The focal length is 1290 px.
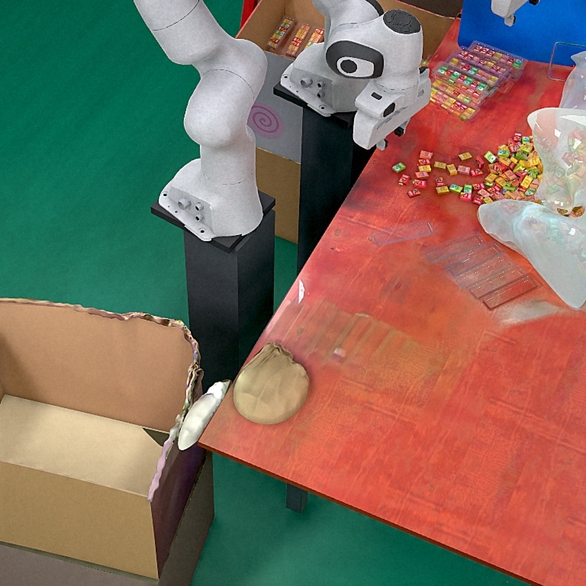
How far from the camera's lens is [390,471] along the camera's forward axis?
7.643 feet

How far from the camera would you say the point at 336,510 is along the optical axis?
3.057 m

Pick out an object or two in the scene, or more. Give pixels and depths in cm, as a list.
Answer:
- clear plastic tray (410, 234): 270.1 cm

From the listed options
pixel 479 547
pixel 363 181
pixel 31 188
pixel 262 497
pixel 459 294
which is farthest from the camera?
pixel 31 188

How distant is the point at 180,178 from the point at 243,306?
0.333 meters

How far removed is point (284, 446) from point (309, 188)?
3.159 ft

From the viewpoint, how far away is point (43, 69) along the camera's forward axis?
404.1 cm

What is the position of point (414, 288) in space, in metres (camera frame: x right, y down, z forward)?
(0.246, -0.008, 2.608)

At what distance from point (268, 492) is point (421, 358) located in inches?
29.56

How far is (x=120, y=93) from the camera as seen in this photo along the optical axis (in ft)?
13.054

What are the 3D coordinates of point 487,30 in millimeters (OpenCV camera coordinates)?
(457, -614, 3020)

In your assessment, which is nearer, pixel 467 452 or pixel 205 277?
pixel 467 452

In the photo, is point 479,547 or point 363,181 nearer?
point 479,547

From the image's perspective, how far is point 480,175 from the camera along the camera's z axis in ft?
9.246

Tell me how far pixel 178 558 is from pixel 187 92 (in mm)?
1735

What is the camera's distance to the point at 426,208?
9.026 feet

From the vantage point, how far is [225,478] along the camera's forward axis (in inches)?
122.29

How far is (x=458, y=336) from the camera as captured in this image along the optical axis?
8.308 feet
